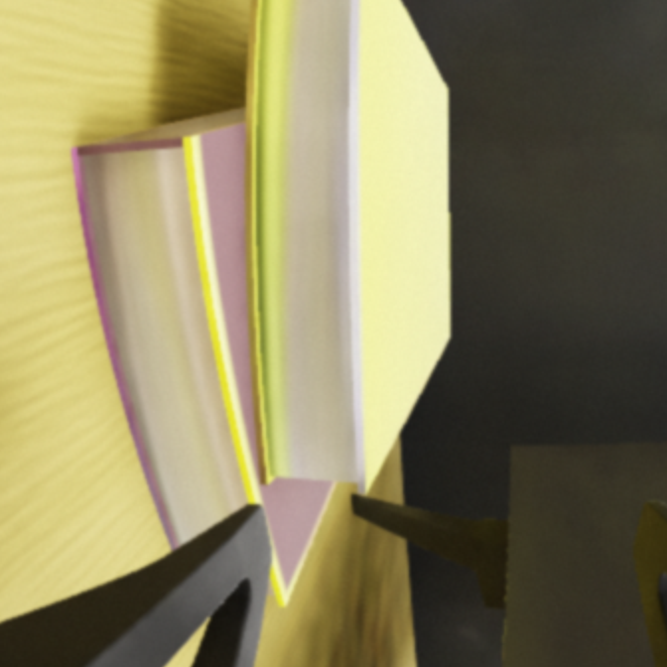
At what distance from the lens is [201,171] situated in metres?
0.151

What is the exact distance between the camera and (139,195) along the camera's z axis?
0.158m

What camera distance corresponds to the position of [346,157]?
168 millimetres

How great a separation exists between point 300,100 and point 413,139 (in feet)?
0.324

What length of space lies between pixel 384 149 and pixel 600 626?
0.273 m

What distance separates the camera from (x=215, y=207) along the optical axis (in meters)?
0.160

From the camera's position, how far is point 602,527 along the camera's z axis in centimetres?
35.8

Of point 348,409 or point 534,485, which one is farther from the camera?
point 534,485

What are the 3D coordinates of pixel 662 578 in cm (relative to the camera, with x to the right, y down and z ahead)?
(5.5, 4.6, 9.1)

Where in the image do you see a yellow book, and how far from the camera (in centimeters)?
(330, 376), 18.2 centimeters

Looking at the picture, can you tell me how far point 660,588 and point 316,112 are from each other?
0.487 ft

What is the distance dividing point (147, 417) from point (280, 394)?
0.046 m

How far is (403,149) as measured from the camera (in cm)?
23.2

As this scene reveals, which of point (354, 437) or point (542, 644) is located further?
point (542, 644)

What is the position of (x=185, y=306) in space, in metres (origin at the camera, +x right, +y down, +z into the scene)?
(-0.042, -0.007, 0.168)

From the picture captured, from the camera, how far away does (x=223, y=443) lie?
0.186 m

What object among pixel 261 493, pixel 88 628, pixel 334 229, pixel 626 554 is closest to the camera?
pixel 88 628

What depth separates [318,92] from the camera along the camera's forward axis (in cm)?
16.6
